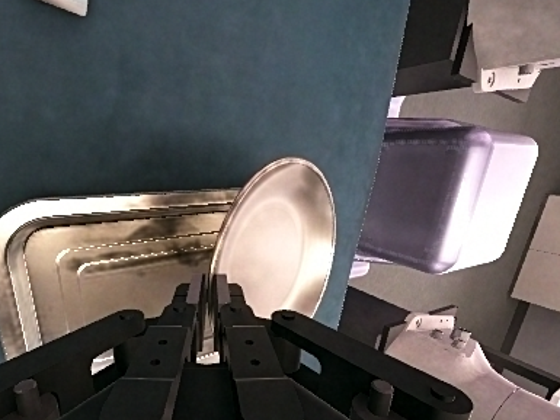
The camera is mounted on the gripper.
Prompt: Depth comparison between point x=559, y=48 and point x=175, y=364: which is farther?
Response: Point x=559, y=48

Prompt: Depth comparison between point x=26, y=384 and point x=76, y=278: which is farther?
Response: Point x=76, y=278

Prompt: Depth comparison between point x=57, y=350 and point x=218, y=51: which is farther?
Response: Point x=218, y=51

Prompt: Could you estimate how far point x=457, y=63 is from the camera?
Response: Approximately 44.7 centimetres

